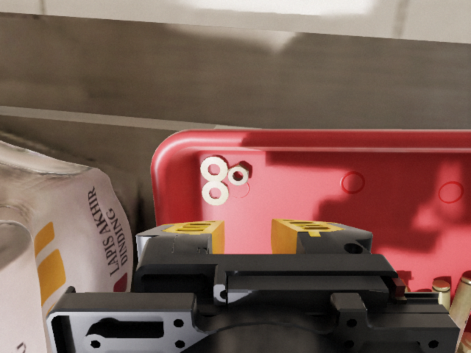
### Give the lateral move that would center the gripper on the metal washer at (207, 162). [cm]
Left: 2.6 cm

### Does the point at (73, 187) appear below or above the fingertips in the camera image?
Above

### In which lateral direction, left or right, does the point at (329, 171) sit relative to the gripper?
Right

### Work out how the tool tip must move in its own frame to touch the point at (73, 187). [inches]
Left: 5.2 in, down: 0.4 in, forward: 3.7 in

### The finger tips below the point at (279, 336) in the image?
No

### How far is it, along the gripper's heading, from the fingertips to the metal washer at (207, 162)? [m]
0.066 m

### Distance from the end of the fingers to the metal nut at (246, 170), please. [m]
0.061 m

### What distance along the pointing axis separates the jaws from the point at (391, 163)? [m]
0.056 m

